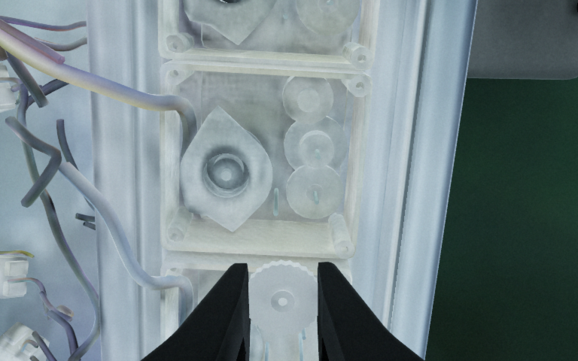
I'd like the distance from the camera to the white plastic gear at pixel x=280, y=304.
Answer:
11.3 cm
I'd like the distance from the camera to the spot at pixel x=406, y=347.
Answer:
7.4 cm
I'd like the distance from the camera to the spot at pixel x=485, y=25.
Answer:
87.3 cm
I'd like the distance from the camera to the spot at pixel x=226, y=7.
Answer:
13.9 cm
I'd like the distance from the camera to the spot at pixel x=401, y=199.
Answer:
18.0 cm
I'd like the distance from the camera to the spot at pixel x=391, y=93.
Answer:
16.1 cm
